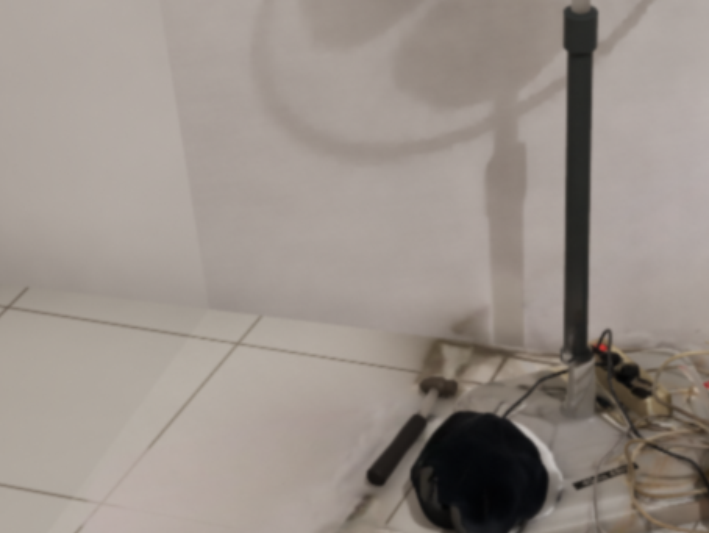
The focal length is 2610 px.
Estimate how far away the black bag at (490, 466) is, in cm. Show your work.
True span ≈ 17.1 cm
Opposite edges: (434, 524), (524, 433)
Span in pixels = sqrt((524 - 434)^2 + (524 - 433)^2) = 128 px
Distance from the camera = focal length * true span / span in pixels = 2610 * 17.1 / 128 = 348.7 cm
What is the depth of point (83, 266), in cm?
404.2
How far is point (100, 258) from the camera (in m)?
4.02
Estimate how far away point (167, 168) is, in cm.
389.9
